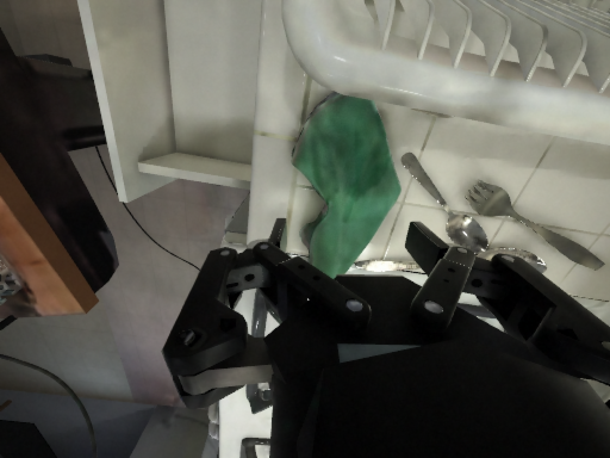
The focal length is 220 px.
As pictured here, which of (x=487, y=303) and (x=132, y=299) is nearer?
(x=487, y=303)

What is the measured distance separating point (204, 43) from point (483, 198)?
1.322 feet

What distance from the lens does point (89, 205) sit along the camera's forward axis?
39.2 cm

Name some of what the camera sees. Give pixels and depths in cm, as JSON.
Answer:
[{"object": "green cloth", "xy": [349, 179], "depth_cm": 18.5}, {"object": "small silver spoon", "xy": [456, 226], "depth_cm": 23.8}]

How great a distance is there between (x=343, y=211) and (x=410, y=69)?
0.110 metres

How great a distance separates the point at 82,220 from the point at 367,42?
498mm

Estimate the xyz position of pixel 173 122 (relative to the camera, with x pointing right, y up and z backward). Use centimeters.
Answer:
(-21.7, 17.6, -37.0)

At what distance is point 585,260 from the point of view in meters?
0.252

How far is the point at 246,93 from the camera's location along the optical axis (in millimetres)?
341

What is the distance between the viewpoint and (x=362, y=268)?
262 mm

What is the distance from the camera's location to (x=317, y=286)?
3.18 inches

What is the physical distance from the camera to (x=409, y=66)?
0.085m

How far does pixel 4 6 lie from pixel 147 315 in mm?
1630

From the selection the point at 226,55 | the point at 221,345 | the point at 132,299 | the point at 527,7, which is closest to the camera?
the point at 221,345

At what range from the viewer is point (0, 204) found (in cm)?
27.2

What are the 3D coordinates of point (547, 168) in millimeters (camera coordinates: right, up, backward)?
(229, 57, -211)

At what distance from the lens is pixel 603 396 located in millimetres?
67

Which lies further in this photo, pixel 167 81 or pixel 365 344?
pixel 167 81
